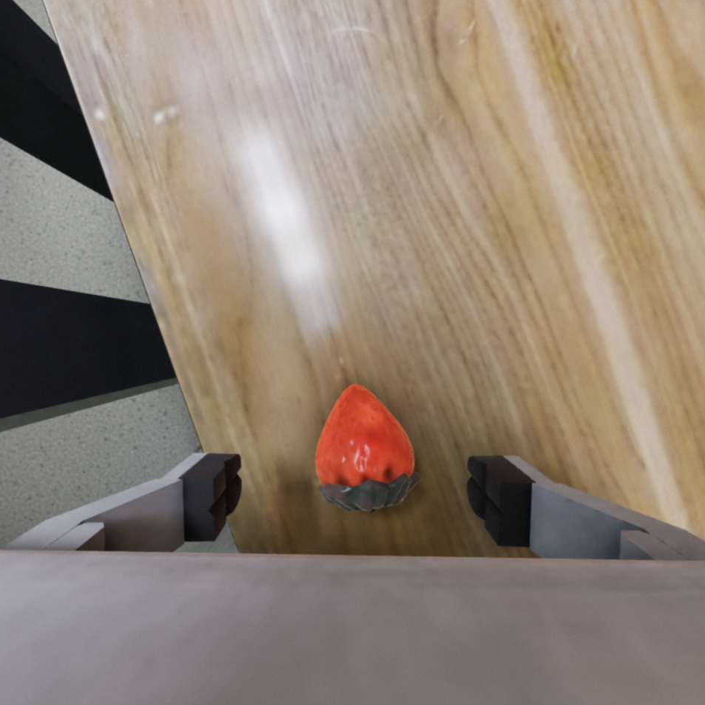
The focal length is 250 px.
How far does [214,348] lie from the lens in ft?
0.417

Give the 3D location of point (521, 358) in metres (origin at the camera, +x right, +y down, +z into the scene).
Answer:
(0.086, 0.001, 0.130)

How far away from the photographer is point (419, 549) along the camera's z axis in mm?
136

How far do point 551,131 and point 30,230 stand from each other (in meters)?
1.706

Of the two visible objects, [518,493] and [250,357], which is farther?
[250,357]

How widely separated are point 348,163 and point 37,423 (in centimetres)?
163.9

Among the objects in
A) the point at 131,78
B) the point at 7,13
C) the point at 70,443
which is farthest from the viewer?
the point at 70,443

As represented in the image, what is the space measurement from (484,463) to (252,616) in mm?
72

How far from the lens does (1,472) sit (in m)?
1.017

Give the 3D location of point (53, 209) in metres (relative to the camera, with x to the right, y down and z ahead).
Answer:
(-1.239, -0.599, 0.939)

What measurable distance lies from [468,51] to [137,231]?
0.630ft

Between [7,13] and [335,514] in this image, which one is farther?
[7,13]

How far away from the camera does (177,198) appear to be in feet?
0.397

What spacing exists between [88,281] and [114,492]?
884 mm

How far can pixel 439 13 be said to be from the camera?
11.6 centimetres

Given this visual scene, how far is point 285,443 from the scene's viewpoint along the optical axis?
5.17 inches

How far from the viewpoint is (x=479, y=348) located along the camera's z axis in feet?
0.423

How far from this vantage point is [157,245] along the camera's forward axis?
12.3 centimetres

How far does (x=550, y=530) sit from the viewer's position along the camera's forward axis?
66 mm

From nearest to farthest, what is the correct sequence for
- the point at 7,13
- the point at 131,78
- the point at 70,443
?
the point at 131,78 < the point at 7,13 < the point at 70,443

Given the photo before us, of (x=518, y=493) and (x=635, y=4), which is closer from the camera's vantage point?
(x=518, y=493)

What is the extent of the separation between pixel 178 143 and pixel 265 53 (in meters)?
0.064

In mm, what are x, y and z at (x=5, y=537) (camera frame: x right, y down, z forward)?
(-1483, 777, 1039)
